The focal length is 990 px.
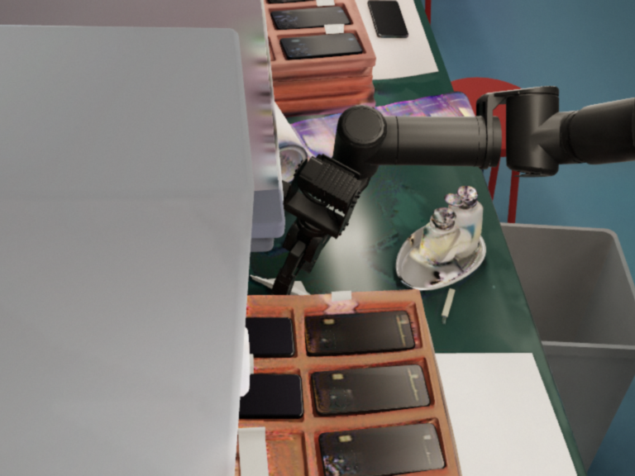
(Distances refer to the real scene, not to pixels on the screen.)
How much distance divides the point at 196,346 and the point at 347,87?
4.744ft

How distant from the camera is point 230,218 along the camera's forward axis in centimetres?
59.1

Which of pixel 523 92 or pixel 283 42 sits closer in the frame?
pixel 523 92

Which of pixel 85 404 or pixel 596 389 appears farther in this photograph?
pixel 596 389

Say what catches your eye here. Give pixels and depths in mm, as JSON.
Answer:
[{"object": "phone", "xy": [386, 11], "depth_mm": 2369}, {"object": "metal dish", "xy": [425, 273], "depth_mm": 1733}, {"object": "light grey box", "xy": [91, 315], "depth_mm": 636}, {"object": "orange tray", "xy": [262, 441], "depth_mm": 1331}]

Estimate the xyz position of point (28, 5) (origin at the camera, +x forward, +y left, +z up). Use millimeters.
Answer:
(1116, 326, 262)

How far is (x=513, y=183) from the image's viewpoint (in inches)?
106.27

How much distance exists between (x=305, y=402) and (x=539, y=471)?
1.194 ft

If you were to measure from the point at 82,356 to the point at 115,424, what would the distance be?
0.265ft

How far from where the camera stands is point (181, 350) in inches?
26.41

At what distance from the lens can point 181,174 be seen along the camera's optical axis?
0.584m

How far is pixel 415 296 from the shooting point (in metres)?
1.517

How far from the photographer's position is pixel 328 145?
6.489 feet

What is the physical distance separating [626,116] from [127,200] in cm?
91.4

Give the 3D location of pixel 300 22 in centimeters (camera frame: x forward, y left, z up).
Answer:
(209.7, 3.6, 45.4)

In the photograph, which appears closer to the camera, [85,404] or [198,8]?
[85,404]

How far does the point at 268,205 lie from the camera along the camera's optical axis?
2.999 ft

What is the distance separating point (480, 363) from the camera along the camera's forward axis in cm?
159.4
